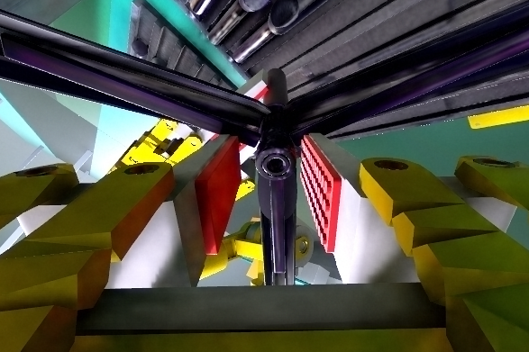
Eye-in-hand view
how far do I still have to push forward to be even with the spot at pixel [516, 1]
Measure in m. Approx. 0.118 m
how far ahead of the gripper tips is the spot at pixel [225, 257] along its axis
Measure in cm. Approx. 24.0 cm
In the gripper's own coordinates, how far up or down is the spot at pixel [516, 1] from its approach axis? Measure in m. 0.090 m up
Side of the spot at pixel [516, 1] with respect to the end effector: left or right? Right
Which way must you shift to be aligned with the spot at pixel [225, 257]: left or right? Left
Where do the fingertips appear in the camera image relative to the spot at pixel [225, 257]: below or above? Above
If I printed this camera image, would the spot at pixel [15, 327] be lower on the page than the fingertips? Yes
